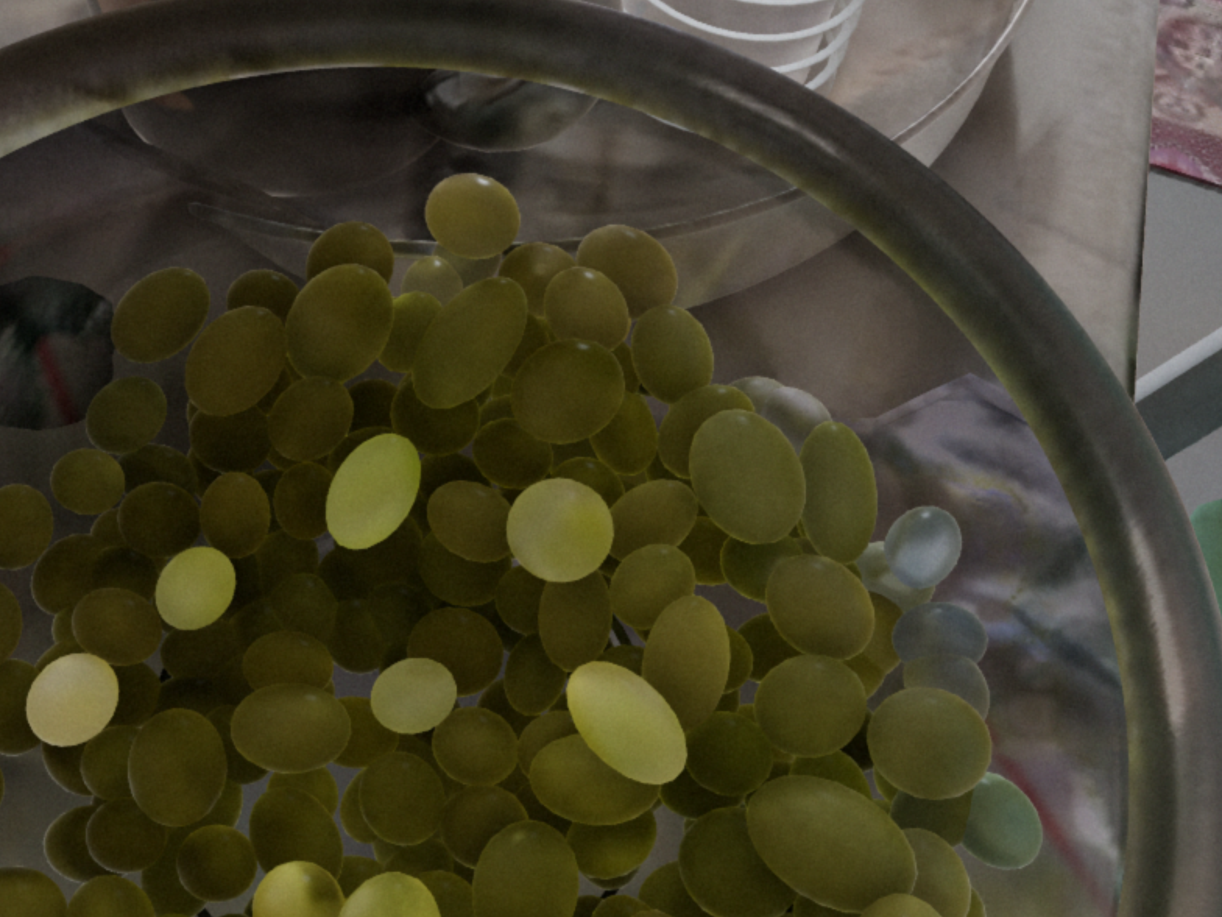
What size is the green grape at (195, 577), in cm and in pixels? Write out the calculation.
Physical size ≈ 1.7 cm
Edges: (195, 547), (195, 629)
Size in the image = 629 − 547 = 82 px
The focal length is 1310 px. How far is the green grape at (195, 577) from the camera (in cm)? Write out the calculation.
Distance = focal length × physical size / size in the image = 1310 × 1.7 / 82 = 27.2 cm
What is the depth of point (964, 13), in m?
0.41
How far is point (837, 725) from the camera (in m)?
0.22
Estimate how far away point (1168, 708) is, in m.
0.20
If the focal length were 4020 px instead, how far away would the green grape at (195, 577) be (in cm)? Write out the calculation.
Distance = focal length × physical size / size in the image = 4020 × 1.7 / 82 = 83.3 cm
